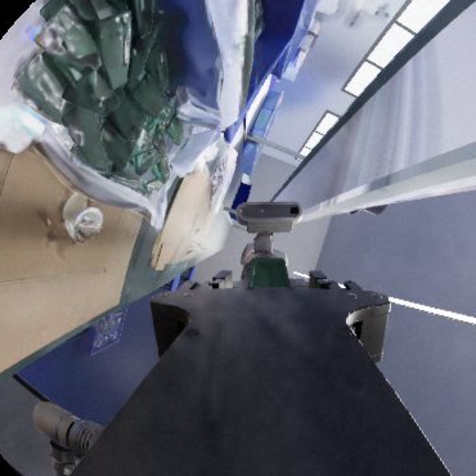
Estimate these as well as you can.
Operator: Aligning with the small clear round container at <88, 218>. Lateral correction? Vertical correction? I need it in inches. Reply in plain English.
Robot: Move 9.0 inches to the left and 2.1 inches up.
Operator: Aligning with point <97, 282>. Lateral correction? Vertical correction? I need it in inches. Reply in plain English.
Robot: Move 11.7 inches to the left and 2.0 inches down.
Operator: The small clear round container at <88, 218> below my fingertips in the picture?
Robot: No.
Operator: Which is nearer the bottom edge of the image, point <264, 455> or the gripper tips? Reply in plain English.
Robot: Point <264, 455> is closer to the bottom edge than the gripper tips.
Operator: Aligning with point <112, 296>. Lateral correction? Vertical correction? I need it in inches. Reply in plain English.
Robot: Move 12.8 inches to the left and 3.9 inches down.
